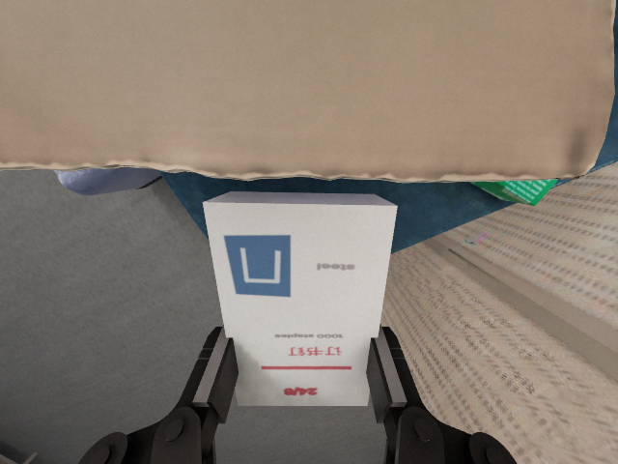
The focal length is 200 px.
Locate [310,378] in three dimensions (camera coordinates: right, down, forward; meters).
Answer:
(0.001, 0.072, 0.098)

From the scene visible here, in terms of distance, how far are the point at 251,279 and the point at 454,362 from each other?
653 millimetres

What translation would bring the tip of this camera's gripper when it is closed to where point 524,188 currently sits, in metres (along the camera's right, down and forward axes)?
(0.248, -0.100, 0.119)

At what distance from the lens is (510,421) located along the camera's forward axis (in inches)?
14.57

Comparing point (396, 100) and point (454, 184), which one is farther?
point (454, 184)

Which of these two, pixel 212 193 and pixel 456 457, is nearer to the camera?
pixel 456 457

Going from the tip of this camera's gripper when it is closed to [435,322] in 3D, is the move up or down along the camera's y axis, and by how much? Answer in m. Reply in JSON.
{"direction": "down", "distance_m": 0.222}

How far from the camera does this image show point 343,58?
0.056 metres

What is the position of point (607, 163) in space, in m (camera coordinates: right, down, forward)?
(0.389, -0.089, 0.258)

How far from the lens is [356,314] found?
85mm

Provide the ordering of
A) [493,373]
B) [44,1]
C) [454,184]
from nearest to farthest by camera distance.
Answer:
[44,1]
[454,184]
[493,373]

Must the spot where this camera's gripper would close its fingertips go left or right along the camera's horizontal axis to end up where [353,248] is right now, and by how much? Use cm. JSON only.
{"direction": "right", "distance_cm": 2.0}

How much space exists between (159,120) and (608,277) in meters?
0.669

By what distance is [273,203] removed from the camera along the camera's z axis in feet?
0.225

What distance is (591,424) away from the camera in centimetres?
29.5

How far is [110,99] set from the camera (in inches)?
2.18

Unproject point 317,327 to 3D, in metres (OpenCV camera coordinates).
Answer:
(0.004, 0.042, 0.087)

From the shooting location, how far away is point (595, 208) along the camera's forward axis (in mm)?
447

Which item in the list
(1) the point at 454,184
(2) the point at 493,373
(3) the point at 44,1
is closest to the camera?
(3) the point at 44,1

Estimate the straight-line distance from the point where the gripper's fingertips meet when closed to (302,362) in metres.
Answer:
0.016

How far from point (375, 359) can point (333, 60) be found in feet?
0.352

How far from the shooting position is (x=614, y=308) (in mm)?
331

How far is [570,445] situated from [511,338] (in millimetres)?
156

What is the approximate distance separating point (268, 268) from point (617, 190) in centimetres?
79.5

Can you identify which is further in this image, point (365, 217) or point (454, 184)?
point (454, 184)

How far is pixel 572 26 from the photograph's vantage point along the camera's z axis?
0.058 m

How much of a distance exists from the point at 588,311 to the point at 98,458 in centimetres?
63.1
